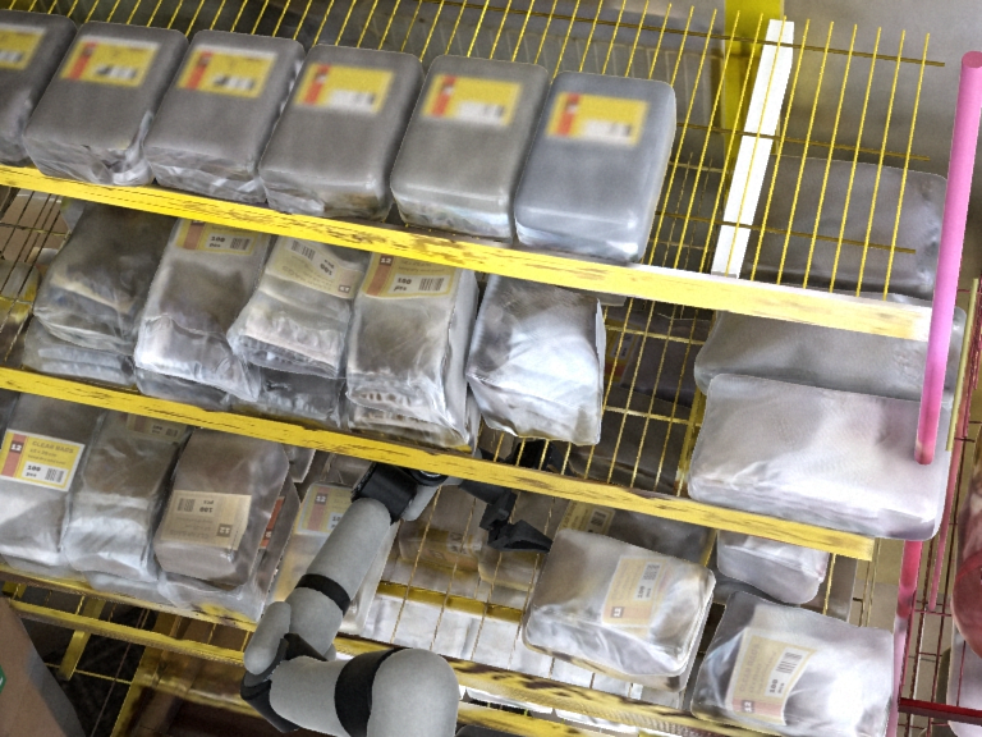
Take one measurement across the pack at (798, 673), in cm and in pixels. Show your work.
Real size ≈ 21.1 cm
Opposite edges: (706, 651), (892, 697)
Apparent size = √((892 − 706)² + (697 − 651)²) = 192 px
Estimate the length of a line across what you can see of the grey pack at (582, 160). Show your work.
Real size ≈ 13.6 cm
Opposite edges: (530, 147), (663, 181)
Apparent size = √((663 − 530)² + (181 − 147)²) = 137 px
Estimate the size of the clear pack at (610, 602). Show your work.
Real size ≈ 19.0 cm
Opposite edges: (539, 580), (699, 630)
Apparent size = √((699 − 539)² + (630 − 580)²) = 168 px
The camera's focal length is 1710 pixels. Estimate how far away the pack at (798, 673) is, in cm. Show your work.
Depth = focal length × real size / apparent size = 1710 × 21.1 / 192 = 187.9 cm
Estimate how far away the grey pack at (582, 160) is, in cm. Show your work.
Depth = focal length × real size / apparent size = 1710 × 13.6 / 137 = 169.8 cm
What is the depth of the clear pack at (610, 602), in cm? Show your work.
Depth = focal length × real size / apparent size = 1710 × 19.0 / 168 = 193.4 cm
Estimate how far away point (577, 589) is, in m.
1.92
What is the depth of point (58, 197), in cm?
253.2
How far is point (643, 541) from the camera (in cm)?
201.5
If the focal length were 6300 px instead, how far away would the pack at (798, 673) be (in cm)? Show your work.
Depth = focal length × real size / apparent size = 6300 × 21.1 / 192 = 692.3 cm
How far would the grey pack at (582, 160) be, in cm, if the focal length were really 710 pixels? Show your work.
Depth = focal length × real size / apparent size = 710 × 13.6 / 137 = 70.5 cm
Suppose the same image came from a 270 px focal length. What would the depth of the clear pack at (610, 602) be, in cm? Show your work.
Depth = focal length × real size / apparent size = 270 × 19.0 / 168 = 30.5 cm
